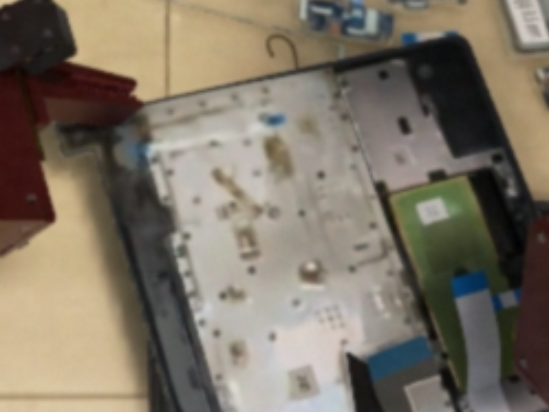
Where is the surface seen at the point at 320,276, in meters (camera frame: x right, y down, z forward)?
(0.025, 0.038, 0.455)

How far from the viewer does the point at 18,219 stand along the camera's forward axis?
33.6 cm

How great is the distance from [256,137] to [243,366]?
128 mm

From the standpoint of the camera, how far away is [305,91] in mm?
488

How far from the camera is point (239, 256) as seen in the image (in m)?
0.449

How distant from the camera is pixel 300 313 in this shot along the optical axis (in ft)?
1.462

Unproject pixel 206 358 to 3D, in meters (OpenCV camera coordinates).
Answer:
(-0.035, 0.078, 0.428)

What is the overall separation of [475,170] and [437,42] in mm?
82

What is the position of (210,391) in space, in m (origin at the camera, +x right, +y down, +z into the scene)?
(-0.033, 0.095, 0.427)

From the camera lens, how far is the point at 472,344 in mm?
438

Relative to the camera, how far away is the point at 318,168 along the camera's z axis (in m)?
0.475

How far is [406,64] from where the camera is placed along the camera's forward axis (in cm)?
51.2

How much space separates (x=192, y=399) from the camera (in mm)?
424

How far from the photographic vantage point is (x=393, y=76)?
0.504m
